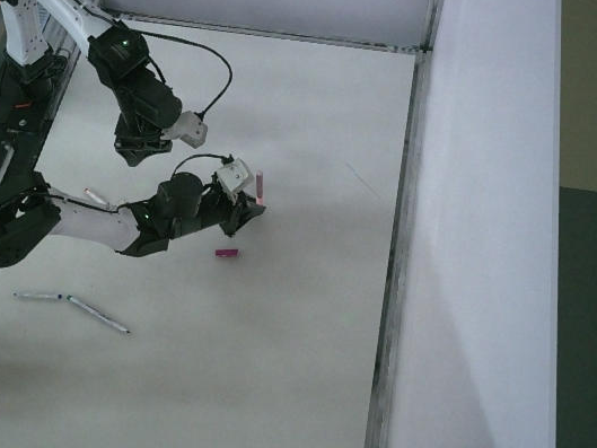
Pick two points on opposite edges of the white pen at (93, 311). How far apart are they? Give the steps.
True span ≈ 13.3 cm
Edge pixels: (67, 296), (129, 332)
Span in pixels = √((129 - 67)² + (332 - 296)²) = 72 px
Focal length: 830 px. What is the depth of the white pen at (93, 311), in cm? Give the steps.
Distance from the camera = focal length × true span / span in pixels = 830 × 13.3 / 72 = 153.3 cm
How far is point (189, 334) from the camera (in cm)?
143.5
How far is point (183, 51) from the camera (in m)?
1.78
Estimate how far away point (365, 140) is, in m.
1.63
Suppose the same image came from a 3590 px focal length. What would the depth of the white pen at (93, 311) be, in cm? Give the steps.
Distance from the camera = focal length × true span / span in pixels = 3590 × 13.3 / 72 = 663.2 cm
